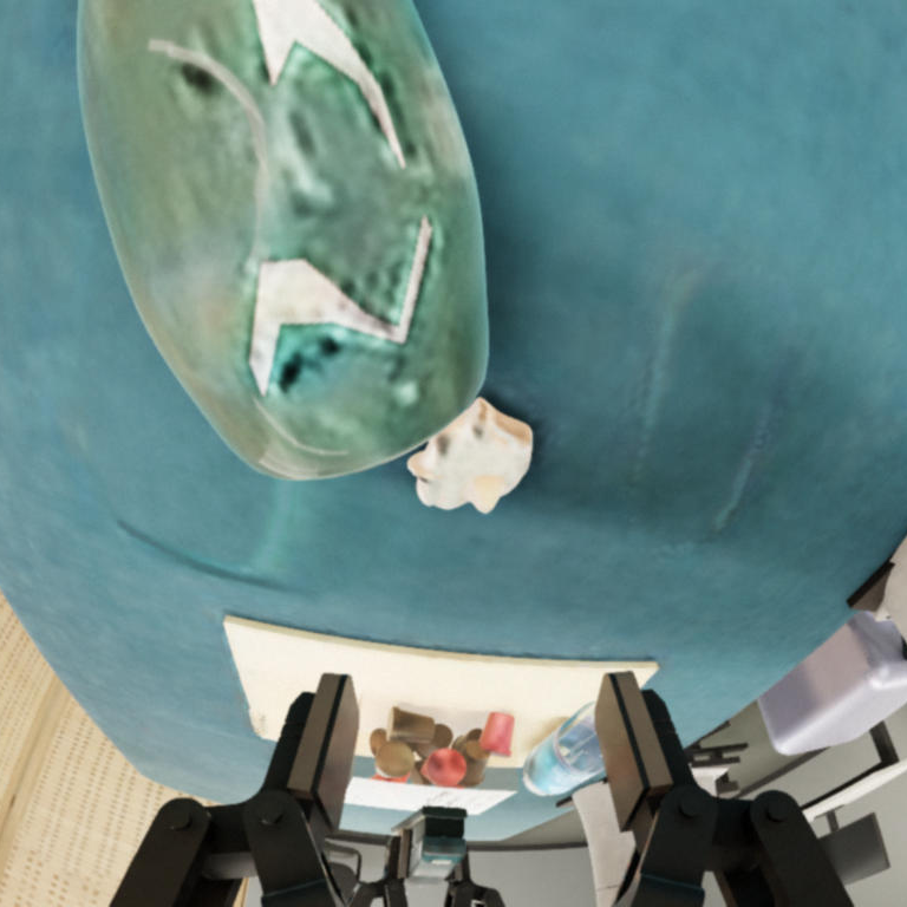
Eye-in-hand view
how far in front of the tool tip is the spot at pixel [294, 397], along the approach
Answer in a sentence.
It's 0.6 centimeters.
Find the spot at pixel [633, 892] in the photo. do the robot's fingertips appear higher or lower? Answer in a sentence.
In the photo, the robot's fingertips appear higher than the spot at pixel [633, 892].
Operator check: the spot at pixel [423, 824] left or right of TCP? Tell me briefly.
Hmm, left.
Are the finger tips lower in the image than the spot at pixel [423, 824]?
No.
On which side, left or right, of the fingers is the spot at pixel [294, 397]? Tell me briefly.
Should be left.
